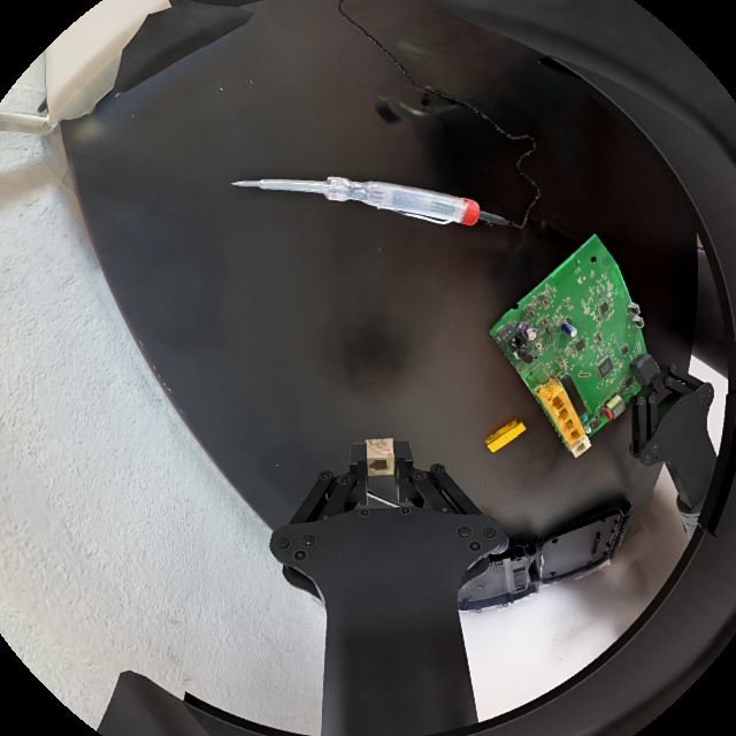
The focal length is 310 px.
How far is the green circuit board at (599, 314) from where the picture was taken? [centimeters] Return JSON.
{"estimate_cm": 17.1}

In three-dimensional space, how far apart are the black plain router case at (591, 542) and the point at (156, 376)? [centimeters] Return JSON.
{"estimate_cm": 51.7}

Guess how far the clear tester screwdriver at (388, 193) is from the lens. [centimeters] Return JSON.
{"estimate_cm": 13.5}

Estimate the camera's range to the black plain router case at (591, 542). [centimeters] Return JSON.
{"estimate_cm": 29.7}

Estimate depth: the point at (671, 292). [centimeters] Return JSON.
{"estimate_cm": 16.4}

